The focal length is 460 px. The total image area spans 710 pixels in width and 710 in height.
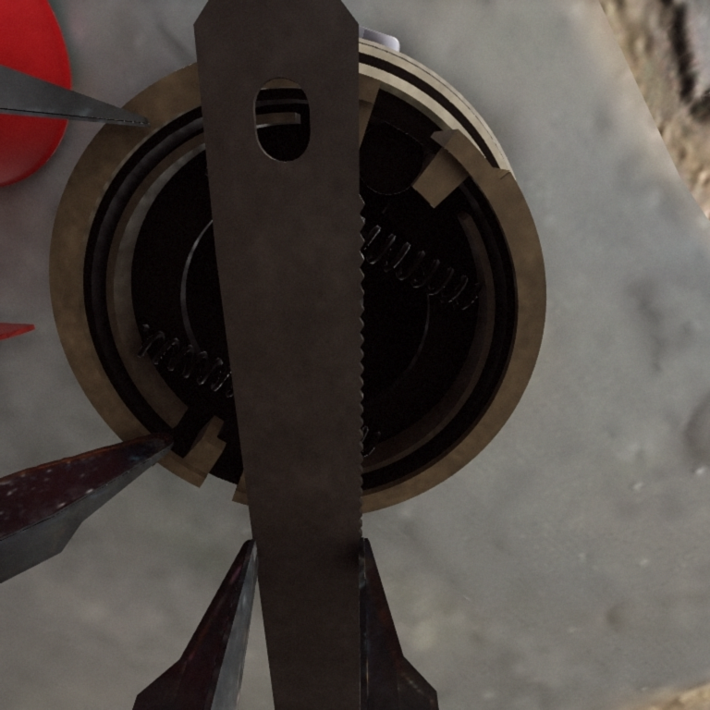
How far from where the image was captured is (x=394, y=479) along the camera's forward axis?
143mm

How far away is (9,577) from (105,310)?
6.7 centimetres

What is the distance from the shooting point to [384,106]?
13.9 centimetres

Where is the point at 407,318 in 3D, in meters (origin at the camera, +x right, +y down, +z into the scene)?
(0.019, -0.013, 0.167)

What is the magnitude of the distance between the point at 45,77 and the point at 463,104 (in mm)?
130

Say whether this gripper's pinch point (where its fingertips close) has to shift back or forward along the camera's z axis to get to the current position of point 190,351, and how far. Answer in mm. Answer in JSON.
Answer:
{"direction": "forward", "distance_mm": 29}

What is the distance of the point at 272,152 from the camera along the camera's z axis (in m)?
0.116

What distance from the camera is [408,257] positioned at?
0.158m

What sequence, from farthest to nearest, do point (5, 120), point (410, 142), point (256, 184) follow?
point (5, 120) > point (410, 142) > point (256, 184)

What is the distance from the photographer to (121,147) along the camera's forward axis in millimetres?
102

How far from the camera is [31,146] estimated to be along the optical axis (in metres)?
0.153

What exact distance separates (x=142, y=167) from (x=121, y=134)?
1.0cm

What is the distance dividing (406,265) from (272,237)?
0.292 feet

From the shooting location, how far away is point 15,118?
5.43 inches

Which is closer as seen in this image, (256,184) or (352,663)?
(256,184)

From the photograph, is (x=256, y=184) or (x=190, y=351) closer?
(x=256, y=184)

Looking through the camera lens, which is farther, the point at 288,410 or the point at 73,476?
the point at 73,476

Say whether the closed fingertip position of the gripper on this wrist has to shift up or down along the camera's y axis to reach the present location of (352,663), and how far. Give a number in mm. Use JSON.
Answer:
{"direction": "down", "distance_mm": 39}

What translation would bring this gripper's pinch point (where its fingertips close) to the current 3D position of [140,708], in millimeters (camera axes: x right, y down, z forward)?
(-23, 12, -36)

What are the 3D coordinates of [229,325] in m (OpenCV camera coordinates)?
(-0.023, -0.005, 0.083)

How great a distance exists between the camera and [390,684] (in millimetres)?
76

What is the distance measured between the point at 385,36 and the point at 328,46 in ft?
0.302

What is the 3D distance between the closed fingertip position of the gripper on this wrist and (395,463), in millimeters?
46

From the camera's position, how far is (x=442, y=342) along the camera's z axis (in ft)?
0.450

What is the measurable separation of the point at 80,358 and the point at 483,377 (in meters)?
0.112

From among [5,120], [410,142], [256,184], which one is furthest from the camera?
[5,120]

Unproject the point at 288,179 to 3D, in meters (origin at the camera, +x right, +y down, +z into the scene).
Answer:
(-0.010, -0.028, 0.073)
